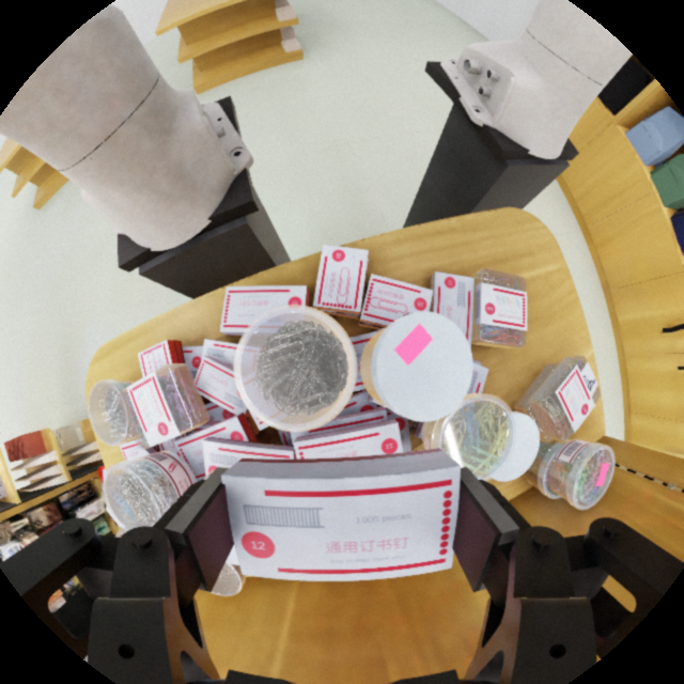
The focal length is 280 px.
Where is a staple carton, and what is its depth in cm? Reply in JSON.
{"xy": [311, 532], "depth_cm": 6.7}
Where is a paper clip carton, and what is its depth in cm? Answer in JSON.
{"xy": [336, 293], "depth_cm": 22.0}
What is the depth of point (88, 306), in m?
1.217
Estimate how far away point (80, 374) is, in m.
1.201
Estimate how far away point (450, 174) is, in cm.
39.8
